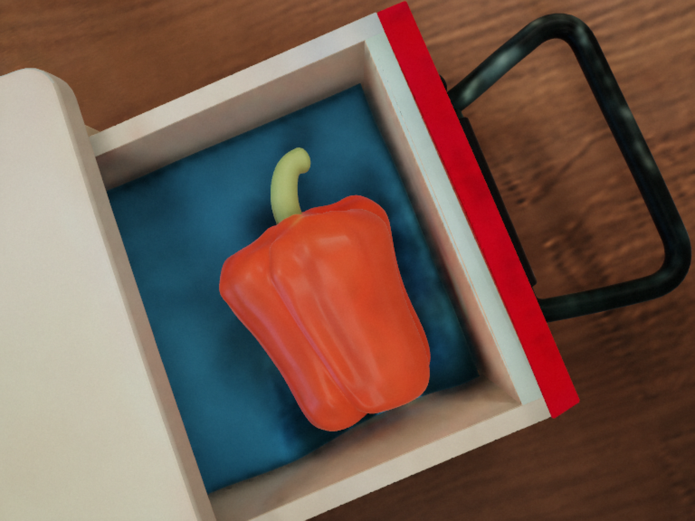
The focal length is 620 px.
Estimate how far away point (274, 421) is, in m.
0.20
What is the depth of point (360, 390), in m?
0.16
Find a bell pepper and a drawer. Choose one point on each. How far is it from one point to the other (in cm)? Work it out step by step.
Bell pepper: pixel (322, 293), depth ~ 15.1 cm
Drawer: pixel (439, 182), depth ~ 16.0 cm
Offset in the image plane ~ 4.1 cm
Depth offset = 16.0 - 15.1 = 0.9 cm
Distance = sqrt(offset in the image plane**2 + depth offset**2) = sqrt(4.1**2 + 0.9**2) = 4.2 cm
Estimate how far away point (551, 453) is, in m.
0.24
